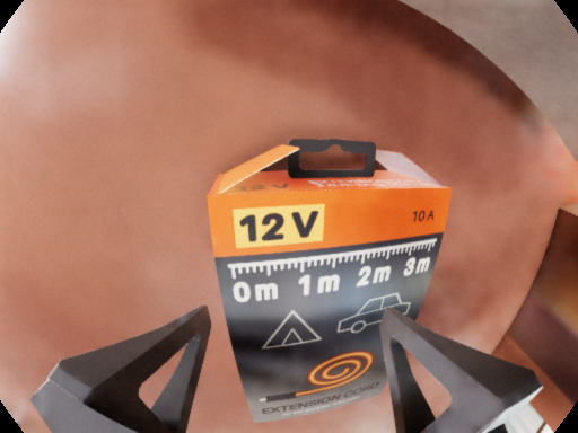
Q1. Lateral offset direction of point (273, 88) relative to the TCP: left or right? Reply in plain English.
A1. Left.

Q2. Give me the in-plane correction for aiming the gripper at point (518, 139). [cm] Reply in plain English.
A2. The offset is 24.2 centimeters right and 10.8 centimeters up.

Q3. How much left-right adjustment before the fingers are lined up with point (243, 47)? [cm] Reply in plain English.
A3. Looks like 2.8 centimeters left.

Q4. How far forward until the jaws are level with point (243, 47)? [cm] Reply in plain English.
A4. It's 3.8 centimeters.

